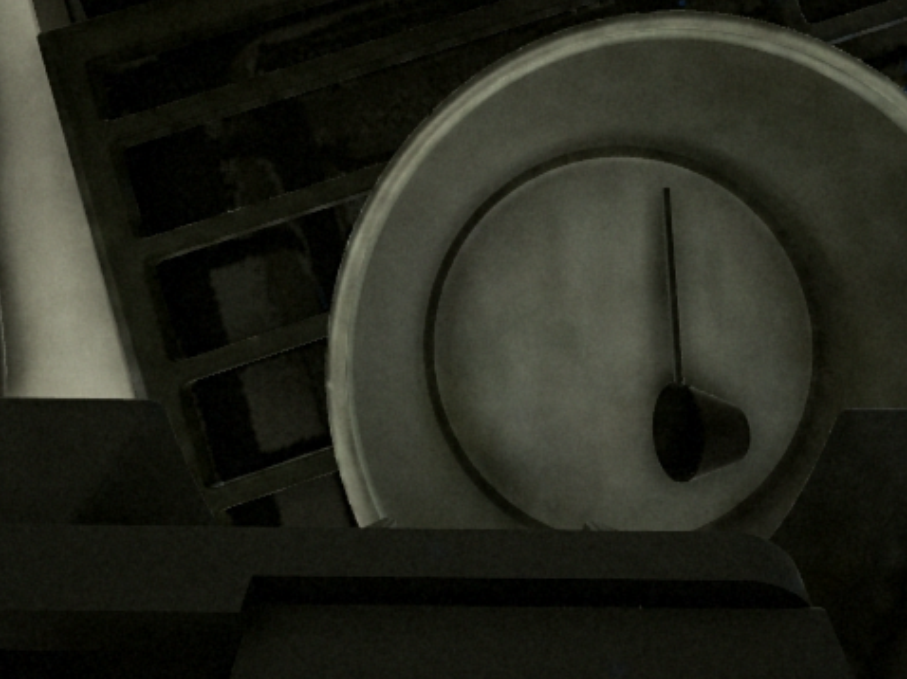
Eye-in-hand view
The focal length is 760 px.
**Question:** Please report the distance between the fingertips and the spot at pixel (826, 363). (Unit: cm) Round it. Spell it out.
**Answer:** Nineteen centimetres

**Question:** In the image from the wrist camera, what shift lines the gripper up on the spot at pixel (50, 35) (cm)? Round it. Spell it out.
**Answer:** Eighteen centimetres to the left, then five centimetres up

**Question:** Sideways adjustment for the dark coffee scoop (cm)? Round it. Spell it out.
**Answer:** Eight centimetres to the right

